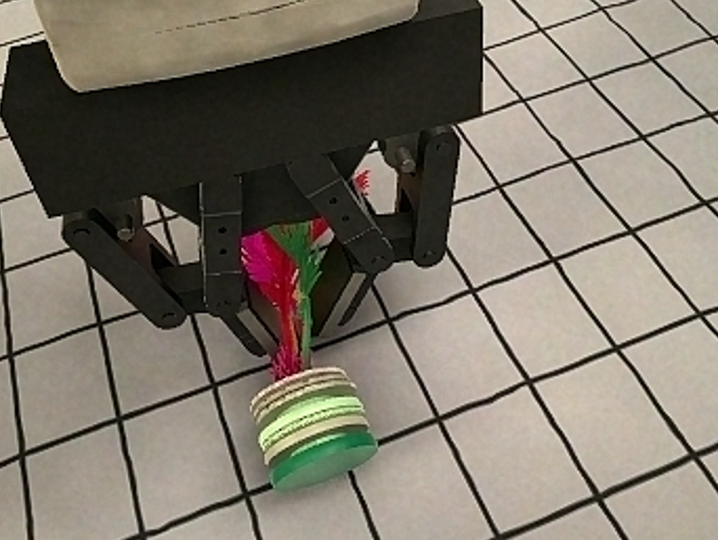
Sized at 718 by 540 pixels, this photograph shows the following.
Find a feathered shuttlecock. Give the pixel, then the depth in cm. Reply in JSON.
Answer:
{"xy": [320, 450], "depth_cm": 25.8}

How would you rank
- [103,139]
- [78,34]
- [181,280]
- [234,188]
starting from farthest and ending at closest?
1. [181,280]
2. [234,188]
3. [103,139]
4. [78,34]

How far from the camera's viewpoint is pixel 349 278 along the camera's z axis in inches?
11.14

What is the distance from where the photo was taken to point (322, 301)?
29.8 centimetres

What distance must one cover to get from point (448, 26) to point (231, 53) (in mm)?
43

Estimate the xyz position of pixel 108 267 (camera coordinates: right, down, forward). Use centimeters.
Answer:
(-8.0, -0.1, 25.0)

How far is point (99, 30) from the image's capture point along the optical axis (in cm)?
11.9

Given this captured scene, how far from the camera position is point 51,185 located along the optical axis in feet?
0.48

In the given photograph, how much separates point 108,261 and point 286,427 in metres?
0.08

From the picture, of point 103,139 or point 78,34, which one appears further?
point 103,139

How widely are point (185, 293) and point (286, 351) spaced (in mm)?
43

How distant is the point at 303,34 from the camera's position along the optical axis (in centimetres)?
12.8

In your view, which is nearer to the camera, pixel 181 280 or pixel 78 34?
pixel 78 34

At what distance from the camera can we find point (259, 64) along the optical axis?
141 mm

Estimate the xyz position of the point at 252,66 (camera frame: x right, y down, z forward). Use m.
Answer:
(-0.020, -0.037, 0.141)

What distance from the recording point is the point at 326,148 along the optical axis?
0.16 metres

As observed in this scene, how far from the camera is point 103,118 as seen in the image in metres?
0.14

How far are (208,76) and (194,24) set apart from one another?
1.9 centimetres
